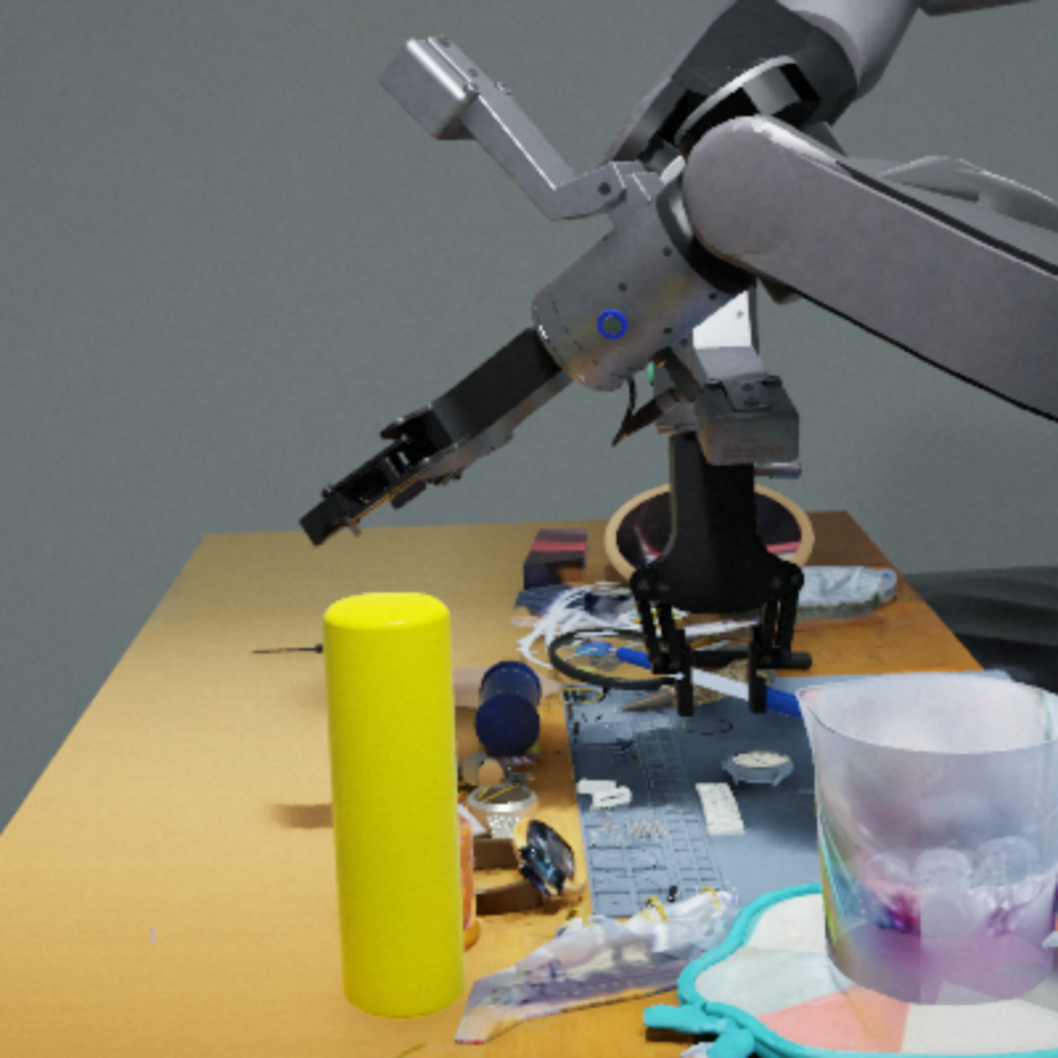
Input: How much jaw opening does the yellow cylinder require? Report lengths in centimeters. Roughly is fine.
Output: 5 cm
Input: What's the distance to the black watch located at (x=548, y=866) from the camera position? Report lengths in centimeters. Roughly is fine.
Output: 89 cm
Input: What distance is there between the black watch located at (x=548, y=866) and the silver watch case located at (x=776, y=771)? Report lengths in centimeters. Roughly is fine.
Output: 20 cm
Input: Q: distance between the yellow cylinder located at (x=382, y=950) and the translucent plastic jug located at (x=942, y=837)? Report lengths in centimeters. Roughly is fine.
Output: 23 cm
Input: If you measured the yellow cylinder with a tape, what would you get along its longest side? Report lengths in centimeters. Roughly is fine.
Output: 18 cm
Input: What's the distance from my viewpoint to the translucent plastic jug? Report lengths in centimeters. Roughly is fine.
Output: 73 cm
